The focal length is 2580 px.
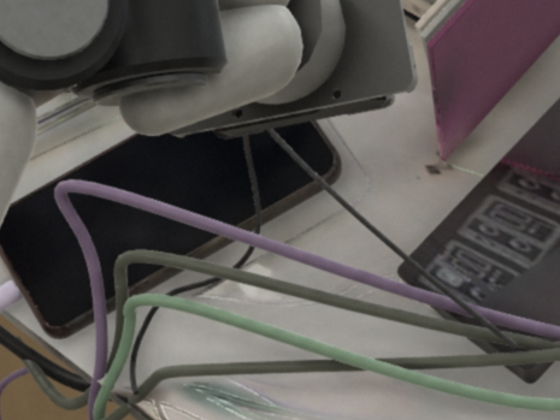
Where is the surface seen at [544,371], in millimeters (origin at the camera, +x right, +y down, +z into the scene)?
(124, 76, 1208)

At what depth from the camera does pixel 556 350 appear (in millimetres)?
1191

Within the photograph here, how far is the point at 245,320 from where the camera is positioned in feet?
3.955

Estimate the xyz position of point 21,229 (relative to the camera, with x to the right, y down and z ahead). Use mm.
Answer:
(-130, 10, 1291)

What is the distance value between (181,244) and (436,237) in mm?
129

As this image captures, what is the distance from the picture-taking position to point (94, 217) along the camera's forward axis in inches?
50.65

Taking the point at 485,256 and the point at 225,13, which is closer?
the point at 225,13

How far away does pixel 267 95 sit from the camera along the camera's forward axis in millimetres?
954

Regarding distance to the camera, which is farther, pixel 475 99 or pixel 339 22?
pixel 475 99

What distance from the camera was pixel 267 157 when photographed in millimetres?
1284

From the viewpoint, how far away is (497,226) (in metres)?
1.231

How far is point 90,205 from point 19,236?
39mm

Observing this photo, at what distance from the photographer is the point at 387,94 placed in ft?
3.282

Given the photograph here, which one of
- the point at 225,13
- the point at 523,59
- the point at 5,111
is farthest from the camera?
the point at 523,59

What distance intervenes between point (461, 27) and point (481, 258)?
110 millimetres

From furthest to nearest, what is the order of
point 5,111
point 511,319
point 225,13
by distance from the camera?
point 511,319
point 225,13
point 5,111

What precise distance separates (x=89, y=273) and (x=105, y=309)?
2.0 centimetres

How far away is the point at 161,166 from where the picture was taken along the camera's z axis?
50.92 inches

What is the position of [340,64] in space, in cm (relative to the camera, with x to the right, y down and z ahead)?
(2.3, -5.7, 100.3)

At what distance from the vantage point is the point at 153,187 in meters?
1.289

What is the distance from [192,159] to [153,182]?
0.022 meters

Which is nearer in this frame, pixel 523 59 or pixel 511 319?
pixel 511 319

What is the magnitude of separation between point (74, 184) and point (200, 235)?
8.4cm
